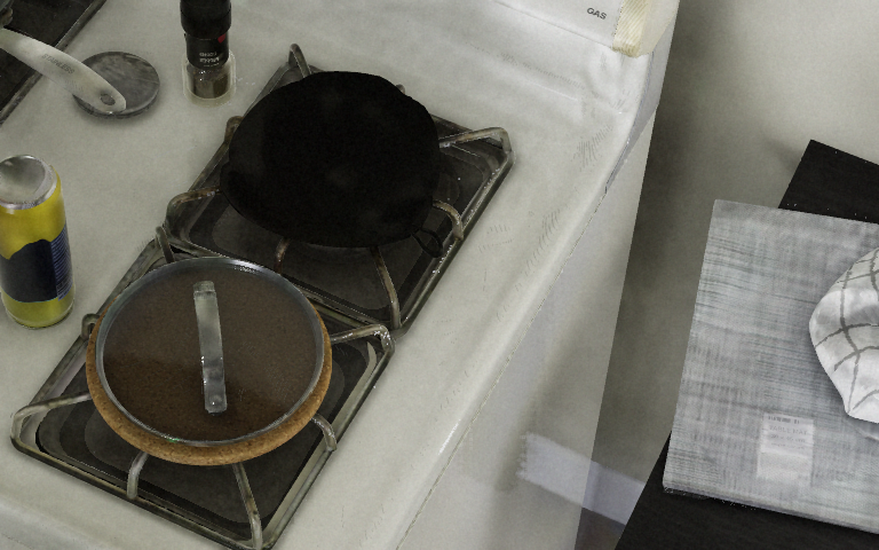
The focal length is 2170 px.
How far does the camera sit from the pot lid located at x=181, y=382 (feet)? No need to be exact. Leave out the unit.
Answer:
5
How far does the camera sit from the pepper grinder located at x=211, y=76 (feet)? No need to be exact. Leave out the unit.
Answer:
6
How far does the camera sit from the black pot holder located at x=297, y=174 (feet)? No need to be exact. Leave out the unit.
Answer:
6
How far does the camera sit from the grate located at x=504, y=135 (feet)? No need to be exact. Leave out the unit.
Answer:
6
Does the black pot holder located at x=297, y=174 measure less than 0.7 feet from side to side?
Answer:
yep
